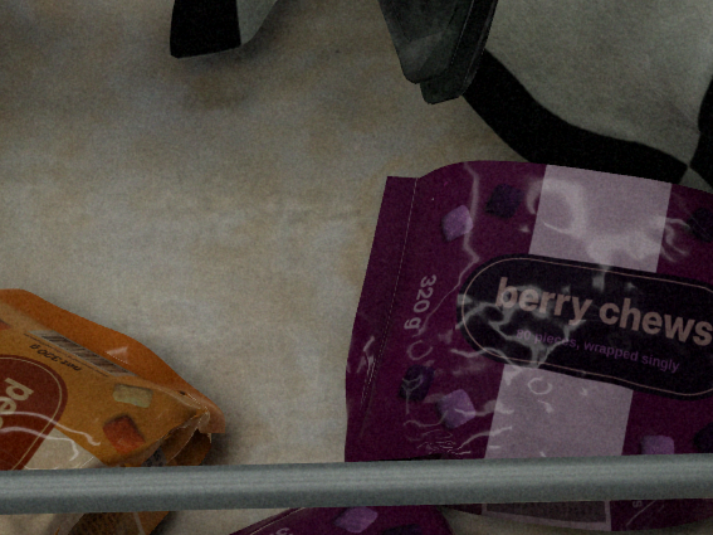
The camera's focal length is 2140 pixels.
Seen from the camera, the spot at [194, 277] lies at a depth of 0.928 metres.
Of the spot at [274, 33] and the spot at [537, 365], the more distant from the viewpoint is the spot at [274, 33].
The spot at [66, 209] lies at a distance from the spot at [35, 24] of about 0.105 metres.
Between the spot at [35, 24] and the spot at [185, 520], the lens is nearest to the spot at [185, 520].
